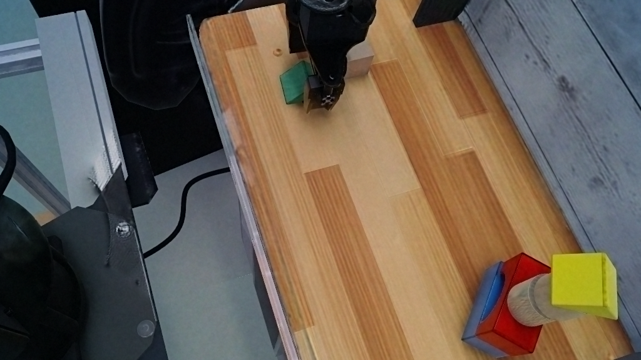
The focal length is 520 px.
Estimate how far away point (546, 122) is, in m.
0.425
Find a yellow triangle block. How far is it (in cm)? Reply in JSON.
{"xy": [594, 282], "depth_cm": 27.1}
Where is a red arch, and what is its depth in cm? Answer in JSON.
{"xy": [511, 330], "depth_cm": 33.3}
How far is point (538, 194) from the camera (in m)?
0.440
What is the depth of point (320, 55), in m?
0.378
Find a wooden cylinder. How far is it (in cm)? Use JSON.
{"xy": [526, 299], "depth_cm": 31.6}
